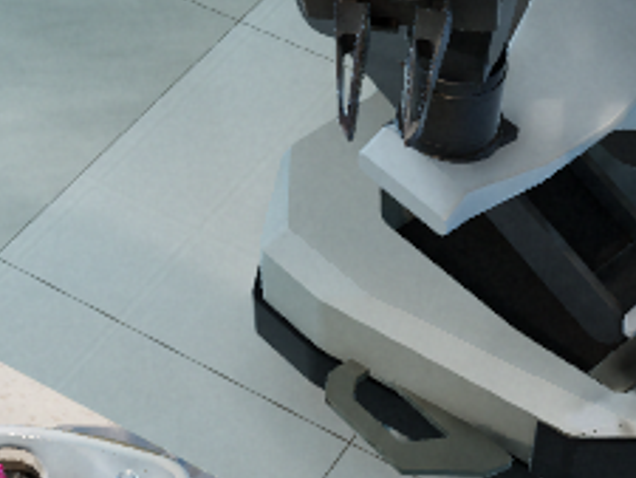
front-most of the surface at <91, 24>, the surface at <383, 318>: surface at <383, 318>
the surface at <148, 18> depth (meters): 2.4
the surface at <371, 89> depth estimate (meters): 2.3
camera depth of the surface at <303, 332> (meters): 1.8
